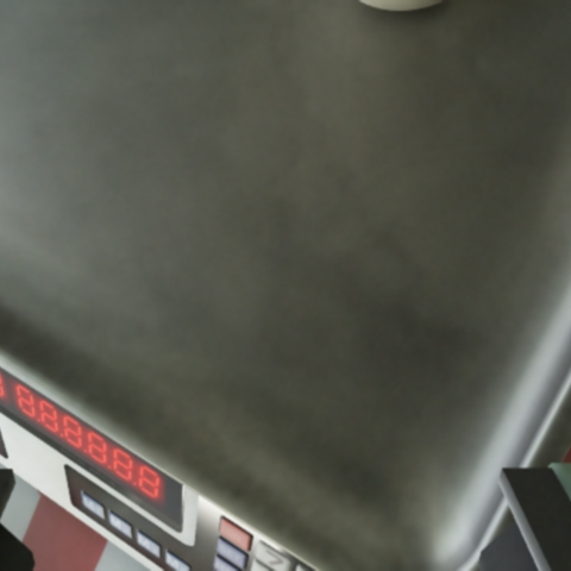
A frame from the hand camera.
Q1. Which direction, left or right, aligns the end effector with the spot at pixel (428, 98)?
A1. Right, judging by the image.

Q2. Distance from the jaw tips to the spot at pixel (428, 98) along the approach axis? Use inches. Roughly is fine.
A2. That'd be 4 inches.

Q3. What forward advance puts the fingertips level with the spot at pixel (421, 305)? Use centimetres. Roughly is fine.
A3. Approx. 6 centimetres.

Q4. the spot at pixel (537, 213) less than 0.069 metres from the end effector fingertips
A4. No

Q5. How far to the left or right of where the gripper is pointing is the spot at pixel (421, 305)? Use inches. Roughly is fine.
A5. About 2 inches to the right.

